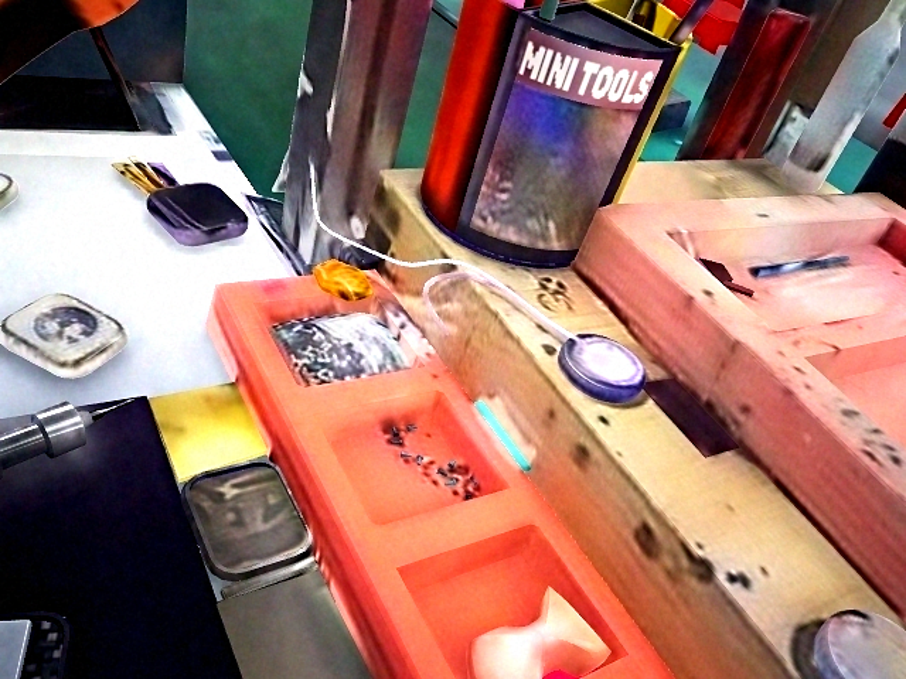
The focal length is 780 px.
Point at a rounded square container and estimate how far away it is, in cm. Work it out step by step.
Position in the image: (224, 505)
Edges: (195, 538), (294, 500)
Size in pixels = √((294 − 195)² + (538 − 500)²) = 106 px
True size ≈ 4.0 cm
Distance = focal length × true size ÷ size in pixels = 780 × 4.0 ÷ 106 = 29.4 cm
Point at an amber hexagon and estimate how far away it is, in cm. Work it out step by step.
Position in the image: (336, 283)
Edges: (313, 269), (372, 292)
Size in pixels = √((372 − 313)² + (292 − 269)²) = 63 px
True size ≈ 3.2 cm
Distance = focal length × true size ÷ size in pixels = 780 × 3.2 ÷ 63 = 39.6 cm
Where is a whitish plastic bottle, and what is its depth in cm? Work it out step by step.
Position in the image: (848, 103)
Edges: (829, 82), (868, 105)
Size in pixels = √((868 − 829)² + (105 − 82)²) = 45 px
True size ≈ 2.9 cm
Distance = focal length × true size ÷ size in pixels = 780 × 2.9 ÷ 45 = 50.3 cm
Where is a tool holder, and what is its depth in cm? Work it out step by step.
Position in the image: (517, 140)
Edges: (440, 99), (644, 146)
Size in pixels = √((644 − 440)² + (146 − 99)²) = 209 px
True size ≈ 9.3 cm
Distance = focal length × true size ÷ size in pixels = 780 × 9.3 ÷ 209 = 34.7 cm
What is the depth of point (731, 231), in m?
0.374
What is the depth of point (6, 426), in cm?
30.1
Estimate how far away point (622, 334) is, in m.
0.343
